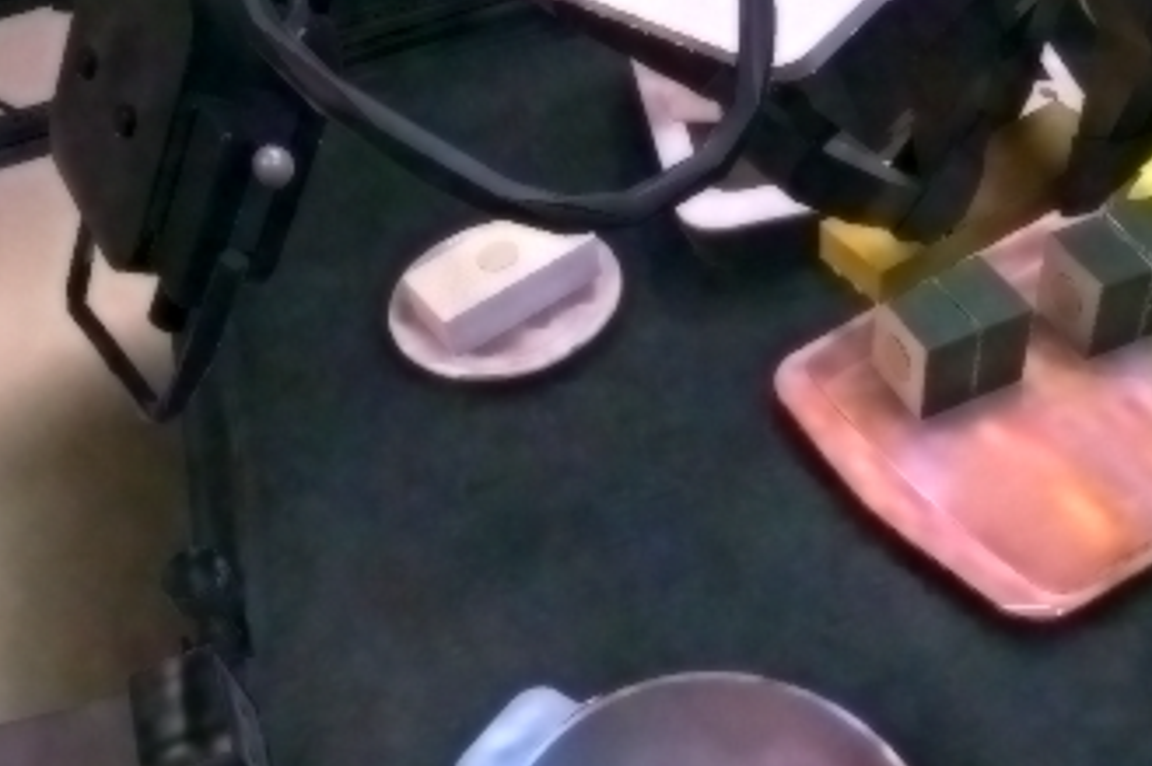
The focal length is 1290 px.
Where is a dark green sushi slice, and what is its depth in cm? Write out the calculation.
Pixel: (1097, 271)
Endpoints: (1047, 243), (1137, 333)
Size in the image = sqrt((1137 - 1047)^2 + (333 - 243)^2) = 127 px
Actual size: about 4.8 cm
Depth = focal length * actual size / size in the image = 1290 * 4.8 / 127 = 48.8 cm
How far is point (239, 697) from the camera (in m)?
0.414
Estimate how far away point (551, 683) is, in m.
0.435
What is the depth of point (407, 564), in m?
0.477
